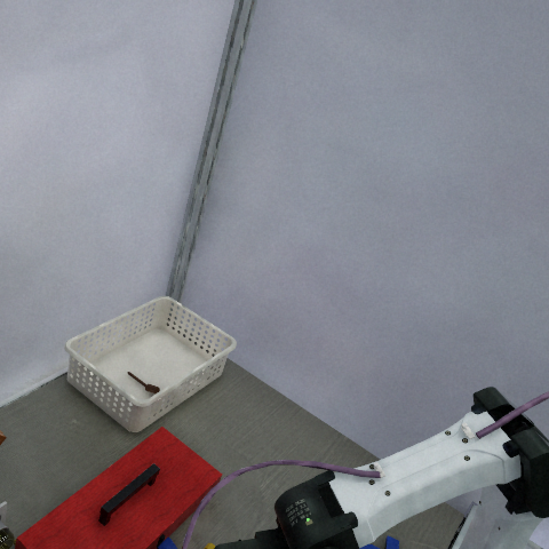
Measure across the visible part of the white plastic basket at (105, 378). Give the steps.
True size ≈ 21.5 cm
Edges: (120, 315), (180, 402)
Size in the image = √((180 - 120)² + (402 - 315)²) = 106 px
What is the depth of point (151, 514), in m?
0.921
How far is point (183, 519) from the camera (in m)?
0.964
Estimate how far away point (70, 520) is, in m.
0.878
